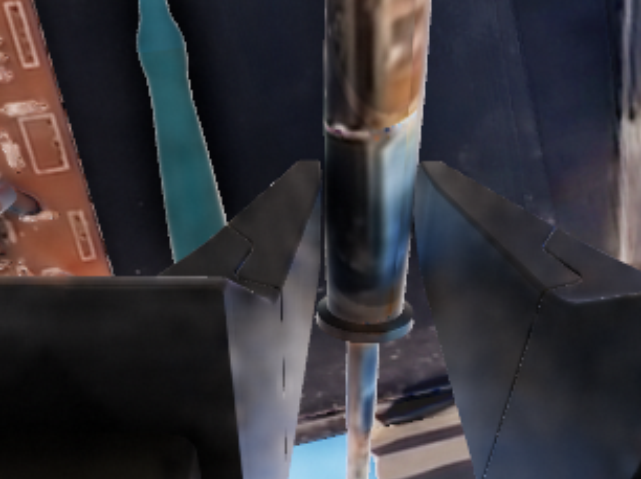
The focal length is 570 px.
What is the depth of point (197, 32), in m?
0.14
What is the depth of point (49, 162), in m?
0.14
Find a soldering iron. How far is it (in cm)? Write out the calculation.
Location: (369, 300)
Endpoints: (324, 169), (416, 174)
Apparent size = sqrt((416 - 324)**2 + (174 - 169)**2) = 92 px
Real size ~ 1.6 cm
Distance from the camera = focal length * real size / apparent size = 570 * 1.6 / 92 = 9.9 cm
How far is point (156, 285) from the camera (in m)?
0.04
